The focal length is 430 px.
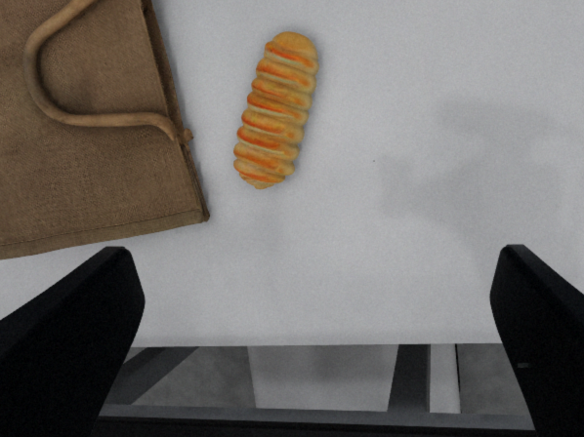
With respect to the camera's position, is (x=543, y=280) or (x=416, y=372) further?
(x=416, y=372)

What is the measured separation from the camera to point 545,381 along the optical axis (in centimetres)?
8.9

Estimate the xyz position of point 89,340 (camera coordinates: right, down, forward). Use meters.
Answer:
(-0.045, 0.028, 0.104)

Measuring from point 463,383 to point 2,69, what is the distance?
1237mm

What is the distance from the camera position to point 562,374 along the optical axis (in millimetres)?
82

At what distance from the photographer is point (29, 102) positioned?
514mm

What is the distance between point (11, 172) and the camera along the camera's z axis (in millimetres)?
532

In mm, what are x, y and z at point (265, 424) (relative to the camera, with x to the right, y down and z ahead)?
(-20, 203, 423)

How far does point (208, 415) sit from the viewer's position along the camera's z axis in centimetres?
48.1

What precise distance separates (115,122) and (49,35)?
0.114 meters

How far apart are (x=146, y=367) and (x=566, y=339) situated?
2.137ft

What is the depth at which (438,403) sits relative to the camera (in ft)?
3.146

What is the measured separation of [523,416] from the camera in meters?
0.382

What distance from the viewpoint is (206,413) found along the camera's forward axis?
0.486 metres

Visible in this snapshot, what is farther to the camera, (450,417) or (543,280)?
(450,417)

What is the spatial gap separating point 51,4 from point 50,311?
0.504 metres

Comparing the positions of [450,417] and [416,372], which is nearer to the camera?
[450,417]
